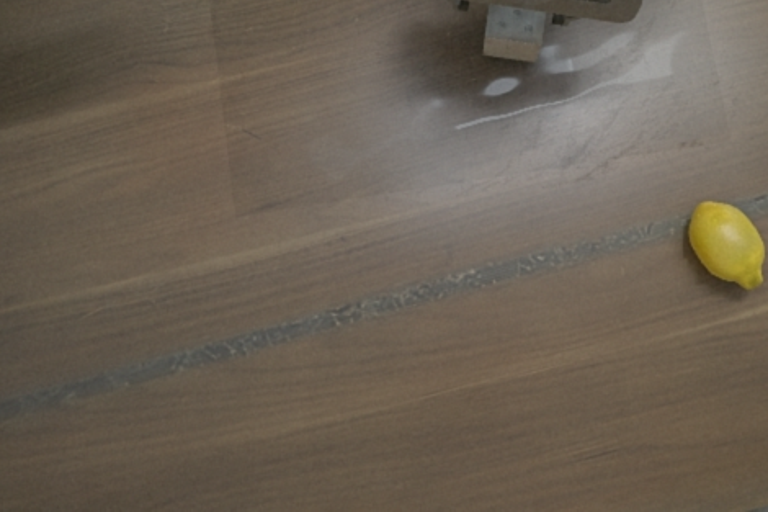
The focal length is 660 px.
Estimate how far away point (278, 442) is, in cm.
61.7
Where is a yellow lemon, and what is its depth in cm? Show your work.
Pixel: (726, 257)
Edge pixels: (698, 204), (758, 284)
Span in pixels = √((758 − 698)² + (284 − 204)²) = 100 px
Physical span ≈ 8.7 cm
Distance from the camera = focal length × physical span ÷ span in pixels = 660 × 8.7 ÷ 100 = 57.4 cm
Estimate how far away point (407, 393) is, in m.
0.623
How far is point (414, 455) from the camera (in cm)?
61.6
